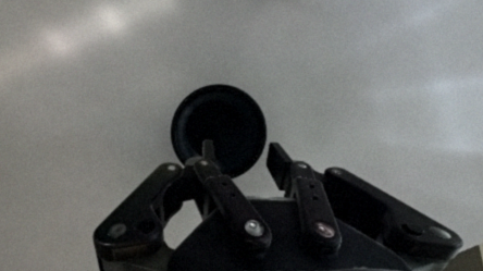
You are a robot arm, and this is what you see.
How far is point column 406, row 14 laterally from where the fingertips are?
274 millimetres right
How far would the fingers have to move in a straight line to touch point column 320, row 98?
221 millimetres
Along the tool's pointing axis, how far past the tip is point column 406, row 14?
197 millimetres
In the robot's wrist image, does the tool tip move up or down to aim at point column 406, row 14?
up
